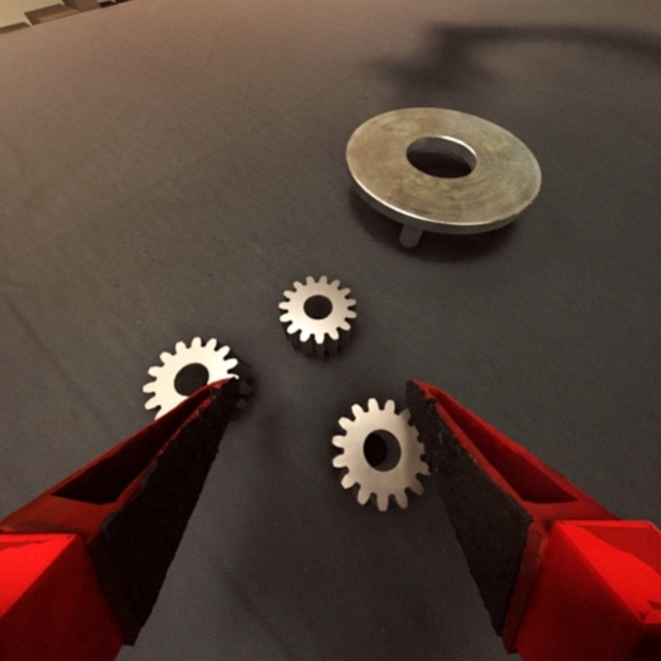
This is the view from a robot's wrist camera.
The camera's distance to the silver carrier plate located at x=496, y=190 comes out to 6.3 in.
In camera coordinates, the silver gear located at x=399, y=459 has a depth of 3.9 in.
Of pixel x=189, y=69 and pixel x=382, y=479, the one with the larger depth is pixel x=189, y=69.
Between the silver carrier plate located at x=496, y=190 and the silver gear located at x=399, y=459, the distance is 6.9 in.
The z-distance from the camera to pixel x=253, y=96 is 11.0 in.
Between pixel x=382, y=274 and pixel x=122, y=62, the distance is 17.6 in.
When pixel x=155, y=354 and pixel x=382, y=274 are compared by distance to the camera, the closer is pixel x=155, y=354.
